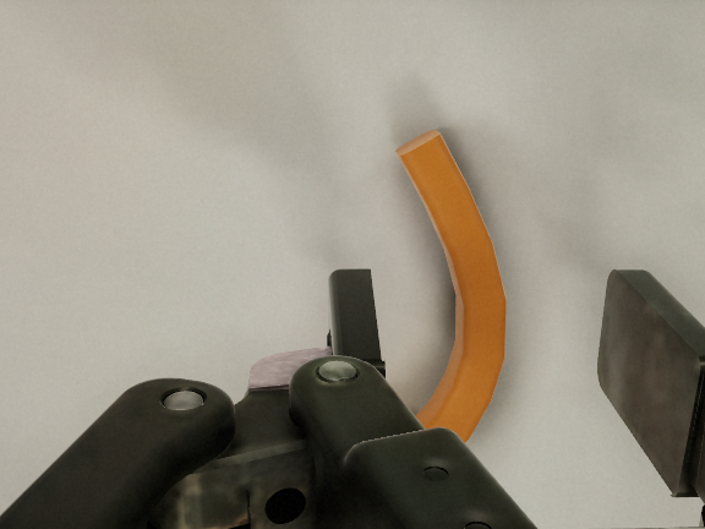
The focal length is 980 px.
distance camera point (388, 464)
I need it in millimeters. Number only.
95
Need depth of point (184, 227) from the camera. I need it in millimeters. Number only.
182
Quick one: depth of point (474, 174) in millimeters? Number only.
183
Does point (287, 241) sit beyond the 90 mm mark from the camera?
yes
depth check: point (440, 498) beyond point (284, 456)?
no
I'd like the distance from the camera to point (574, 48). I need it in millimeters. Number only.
179
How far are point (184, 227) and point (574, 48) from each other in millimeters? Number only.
79
